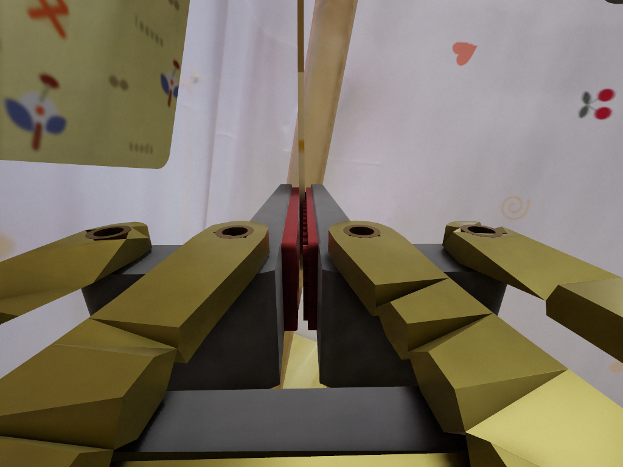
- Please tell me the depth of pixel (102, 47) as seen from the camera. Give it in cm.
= 7
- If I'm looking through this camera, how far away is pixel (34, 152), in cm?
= 7
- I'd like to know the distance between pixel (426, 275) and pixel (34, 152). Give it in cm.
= 9
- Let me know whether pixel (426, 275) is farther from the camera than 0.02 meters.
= yes
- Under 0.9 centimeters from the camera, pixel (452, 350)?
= no
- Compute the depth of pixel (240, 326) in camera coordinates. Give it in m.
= 0.04
